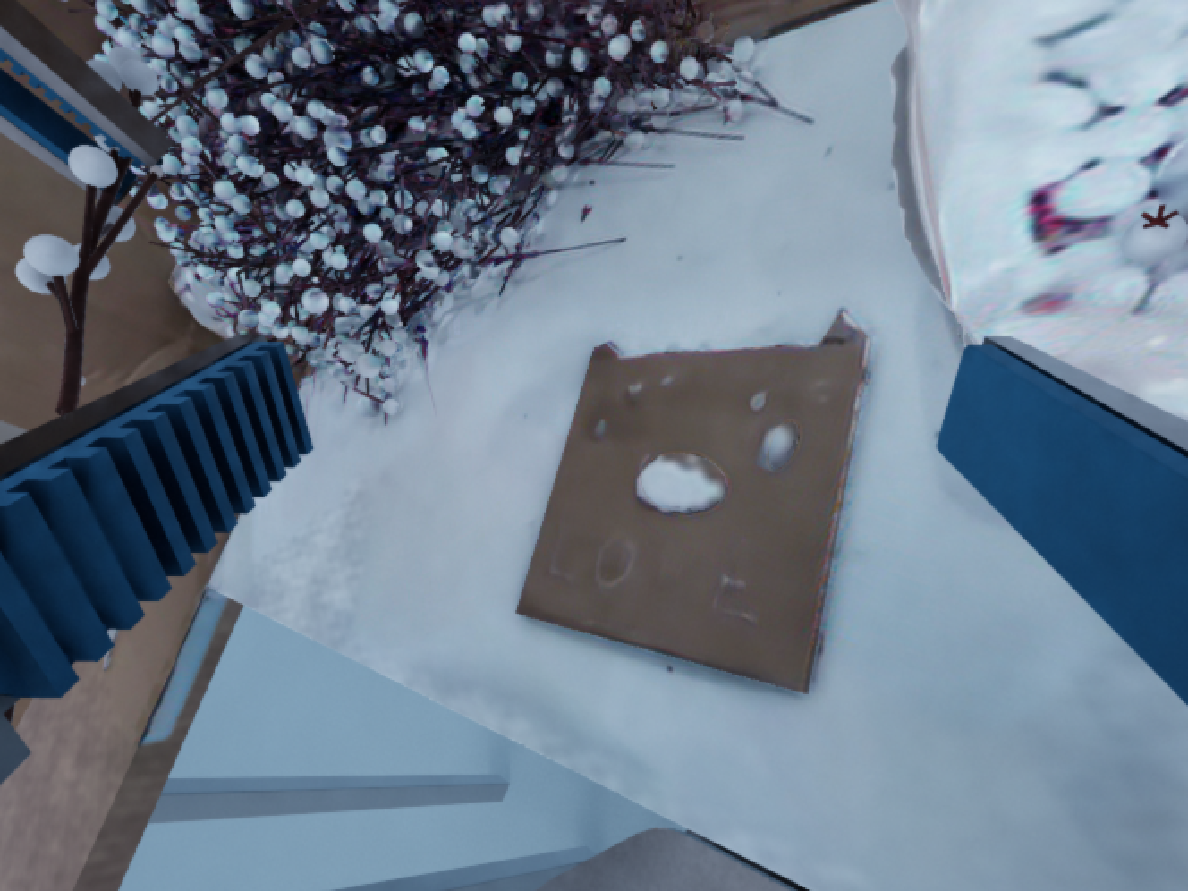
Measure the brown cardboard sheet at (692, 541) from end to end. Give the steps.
Real size ≈ 14.4 cm
Edge pixels: (661, 654), (746, 347)
Size in the image = √((746 − 661)² + (654 − 347)²) = 319 px
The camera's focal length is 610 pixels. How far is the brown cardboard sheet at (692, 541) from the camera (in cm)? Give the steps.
Depth = focal length × real size ÷ size in the image = 610 × 14.4 ÷ 319 = 27.5 cm
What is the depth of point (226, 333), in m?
0.593
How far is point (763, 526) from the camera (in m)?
0.248
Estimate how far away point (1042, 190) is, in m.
0.174
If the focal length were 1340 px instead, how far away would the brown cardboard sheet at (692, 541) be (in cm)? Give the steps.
Depth = focal length × real size ÷ size in the image = 1340 × 14.4 ÷ 319 = 60.5 cm
